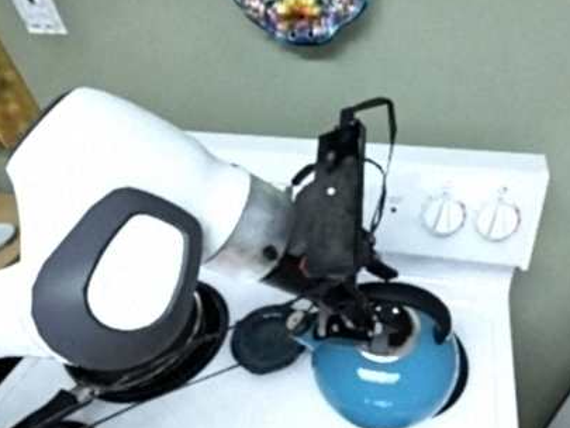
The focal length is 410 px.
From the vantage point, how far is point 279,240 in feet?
1.085

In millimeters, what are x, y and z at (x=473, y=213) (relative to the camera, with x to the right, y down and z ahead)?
(269, -1, 541)

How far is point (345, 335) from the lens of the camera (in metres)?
0.367

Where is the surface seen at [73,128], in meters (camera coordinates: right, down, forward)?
(-0.119, -0.048, 0.272)

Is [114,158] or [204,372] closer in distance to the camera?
[114,158]

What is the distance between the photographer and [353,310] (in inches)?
15.72

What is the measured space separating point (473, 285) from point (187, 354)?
1.590 ft

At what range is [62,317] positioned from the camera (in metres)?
0.241

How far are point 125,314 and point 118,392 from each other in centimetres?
47.4

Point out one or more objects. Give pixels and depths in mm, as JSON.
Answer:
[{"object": "blue kettle", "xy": [383, 410], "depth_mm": 447}, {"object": "stove knob", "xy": [498, 216], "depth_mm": 507}]

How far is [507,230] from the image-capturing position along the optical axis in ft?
1.709

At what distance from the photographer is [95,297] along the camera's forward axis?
0.244 meters

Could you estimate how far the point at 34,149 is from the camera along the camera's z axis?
0.876 ft

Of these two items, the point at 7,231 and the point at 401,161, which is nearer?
the point at 401,161

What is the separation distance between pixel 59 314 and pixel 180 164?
117 millimetres

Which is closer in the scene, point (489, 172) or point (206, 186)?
point (206, 186)

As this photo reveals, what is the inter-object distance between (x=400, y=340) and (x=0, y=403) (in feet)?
1.954

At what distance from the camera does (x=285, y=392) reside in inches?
22.93
